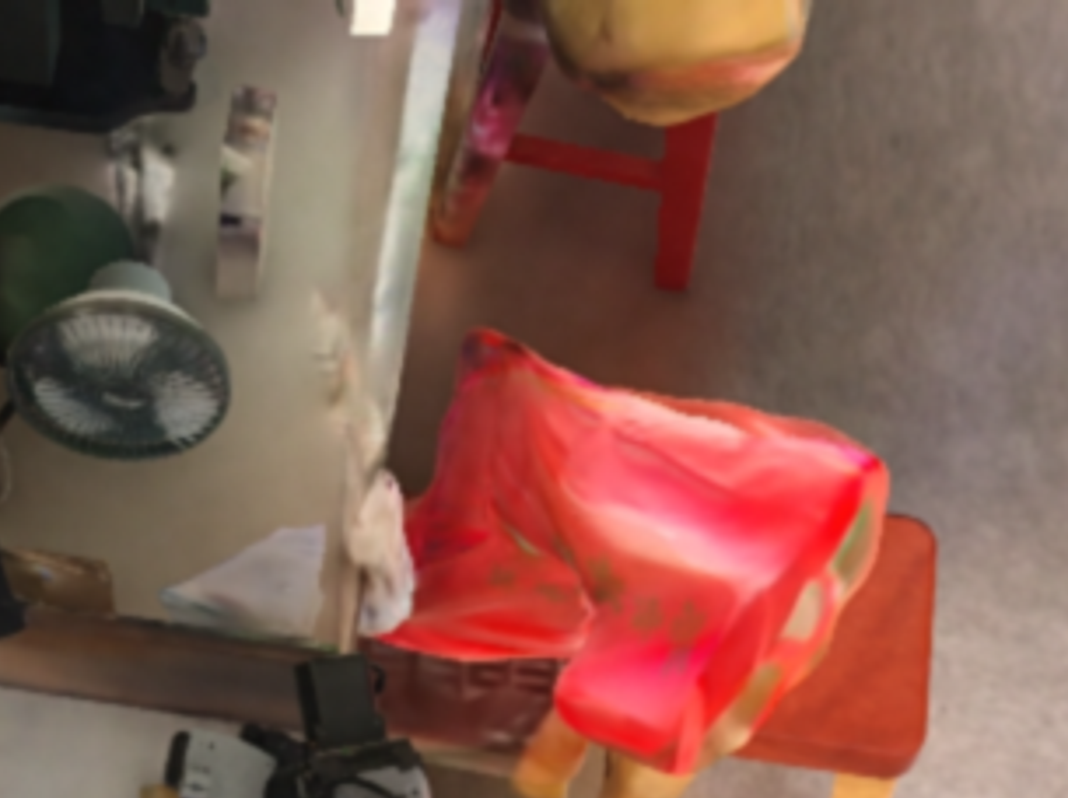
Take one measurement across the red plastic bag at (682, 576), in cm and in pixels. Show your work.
True size ≈ 38.6 cm
Edge pixels: (430, 485), (832, 631)
Apparent size = √((832 - 430)² + (631 - 485)²) = 428 px
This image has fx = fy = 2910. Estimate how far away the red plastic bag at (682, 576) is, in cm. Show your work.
Distance = focal length × true size / apparent size = 2910 × 38.6 / 428 = 262.4 cm
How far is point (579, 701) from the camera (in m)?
2.44
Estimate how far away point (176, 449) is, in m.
2.20
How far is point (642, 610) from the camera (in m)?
2.47
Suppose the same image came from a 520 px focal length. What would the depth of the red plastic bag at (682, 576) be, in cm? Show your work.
Distance = focal length × true size / apparent size = 520 × 38.6 / 428 = 46.9 cm
